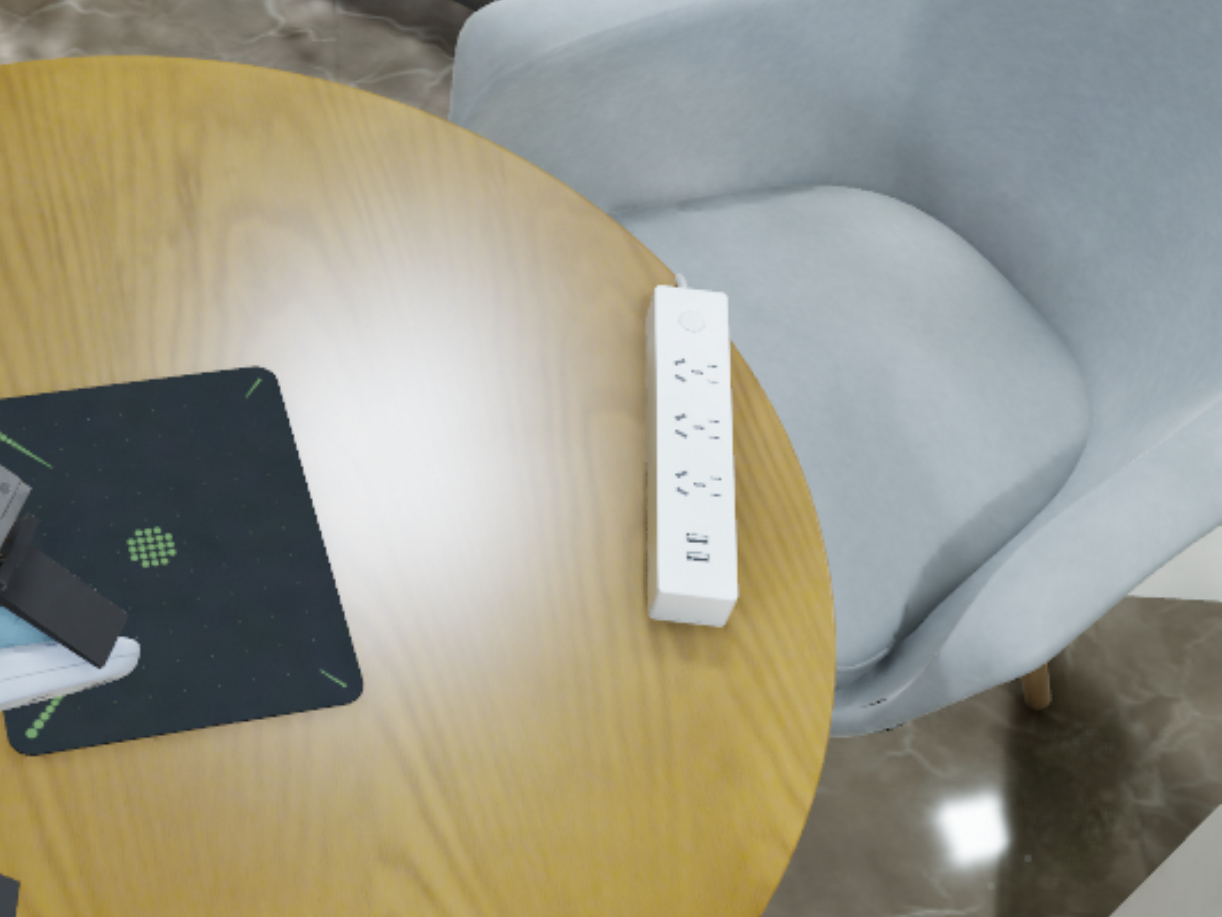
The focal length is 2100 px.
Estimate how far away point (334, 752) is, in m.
1.179
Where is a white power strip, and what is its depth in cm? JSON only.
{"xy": [687, 352], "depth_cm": 132.3}
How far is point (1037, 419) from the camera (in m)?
1.753
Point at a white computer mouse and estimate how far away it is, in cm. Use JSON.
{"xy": [1, 667], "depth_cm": 95.3}
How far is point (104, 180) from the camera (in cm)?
140.3
